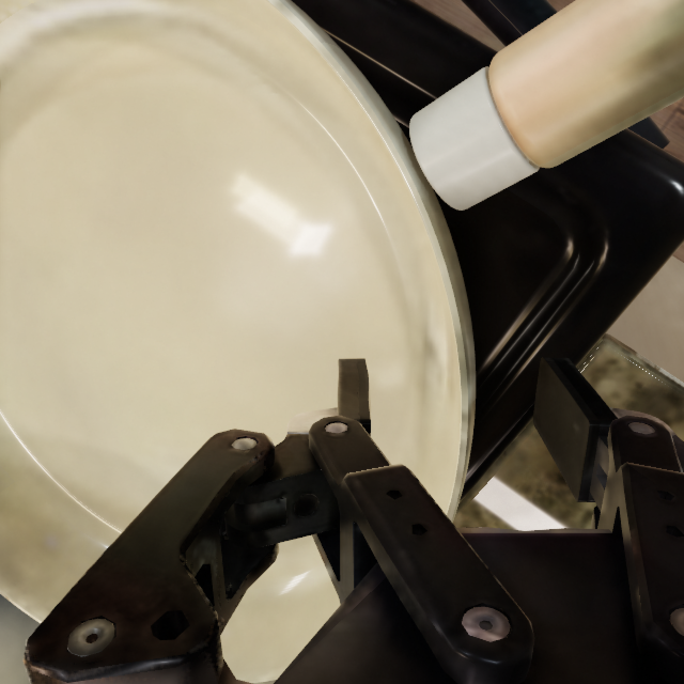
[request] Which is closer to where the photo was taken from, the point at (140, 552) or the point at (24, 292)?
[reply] point at (140, 552)
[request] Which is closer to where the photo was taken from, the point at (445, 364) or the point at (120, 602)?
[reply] point at (120, 602)
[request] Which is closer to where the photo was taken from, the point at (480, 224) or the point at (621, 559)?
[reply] point at (621, 559)
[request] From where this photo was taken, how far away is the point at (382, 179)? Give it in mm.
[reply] 197
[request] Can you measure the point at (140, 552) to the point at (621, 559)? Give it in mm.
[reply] 73
